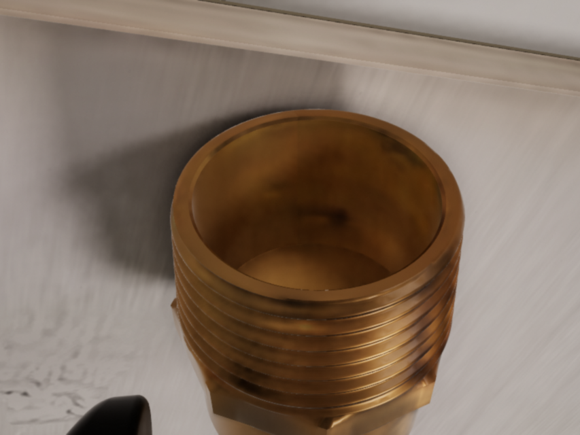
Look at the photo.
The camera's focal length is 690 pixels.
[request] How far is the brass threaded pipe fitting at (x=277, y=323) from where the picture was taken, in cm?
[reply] 6.5 cm
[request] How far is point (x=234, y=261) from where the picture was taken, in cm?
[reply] 9.3 cm
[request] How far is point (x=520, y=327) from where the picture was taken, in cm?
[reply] 13.3 cm
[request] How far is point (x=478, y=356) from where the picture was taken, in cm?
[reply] 13.7 cm
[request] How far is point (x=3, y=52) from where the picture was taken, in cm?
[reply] 7.5 cm
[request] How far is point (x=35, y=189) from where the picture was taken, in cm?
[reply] 9.0 cm
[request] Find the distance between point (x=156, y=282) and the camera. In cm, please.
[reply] 10.6 cm
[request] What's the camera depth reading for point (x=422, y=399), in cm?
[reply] 7.9 cm
